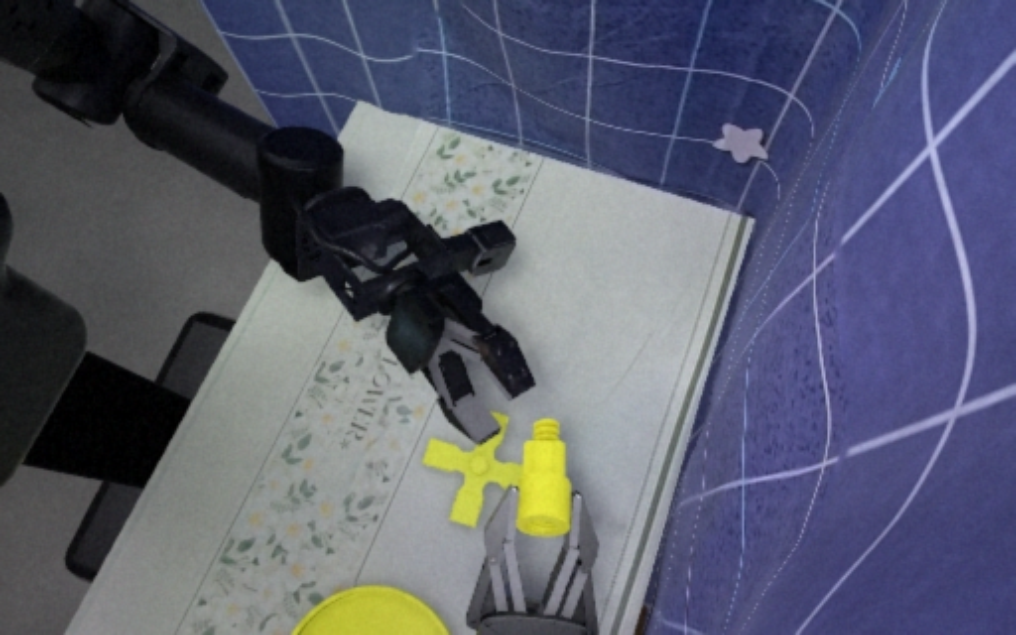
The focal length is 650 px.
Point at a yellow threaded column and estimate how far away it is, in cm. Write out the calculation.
Position in the image: (550, 497)
Edge pixels: (543, 419), (543, 535)
Span in the image = 535 - 419 = 116 px
Physical span ≈ 9.1 cm
Distance = focal length * physical span / span in the image = 650 * 9.1 / 116 = 51.0 cm
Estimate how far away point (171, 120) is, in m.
0.64
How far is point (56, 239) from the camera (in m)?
1.76
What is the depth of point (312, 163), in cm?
58.2
